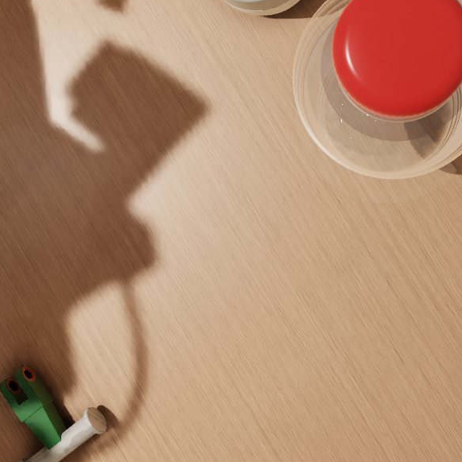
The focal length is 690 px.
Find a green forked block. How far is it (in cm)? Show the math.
Pixel: (33, 393)
Opposite edges: (14, 378), (67, 454)
Apparent size = sqrt((67 - 14)**2 + (454 - 378)**2) = 93 px
True size ~ 5.2 cm
Distance from the camera = focal length * true size / apparent size = 690 * 5.2 / 93 = 38.6 cm
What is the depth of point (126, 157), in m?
0.373
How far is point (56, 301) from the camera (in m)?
0.379
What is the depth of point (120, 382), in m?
0.375
